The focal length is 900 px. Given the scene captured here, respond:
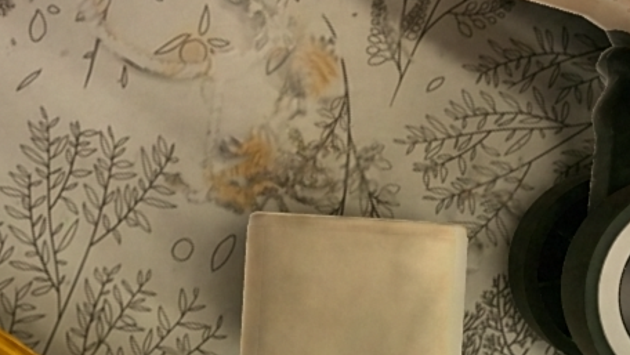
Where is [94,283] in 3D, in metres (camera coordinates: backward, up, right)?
(-0.250, -0.030, -0.062)

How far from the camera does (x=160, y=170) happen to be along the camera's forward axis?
25.1cm

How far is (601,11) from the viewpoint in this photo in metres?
0.218

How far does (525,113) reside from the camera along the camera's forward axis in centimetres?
25.4

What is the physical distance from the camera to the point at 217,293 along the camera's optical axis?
251mm

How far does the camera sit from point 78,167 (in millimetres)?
251

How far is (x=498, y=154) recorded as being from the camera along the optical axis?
0.831ft

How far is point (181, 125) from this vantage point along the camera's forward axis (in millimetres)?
252

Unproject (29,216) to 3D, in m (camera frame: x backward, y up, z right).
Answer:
(-0.250, -0.011, -0.080)

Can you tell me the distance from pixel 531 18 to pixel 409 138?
0.158 ft

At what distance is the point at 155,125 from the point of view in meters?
0.252

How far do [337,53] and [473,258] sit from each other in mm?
69

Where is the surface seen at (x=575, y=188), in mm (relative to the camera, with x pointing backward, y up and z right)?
(-235, -3, 68)

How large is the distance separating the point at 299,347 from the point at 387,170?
67 millimetres

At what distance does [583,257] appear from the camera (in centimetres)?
20.1
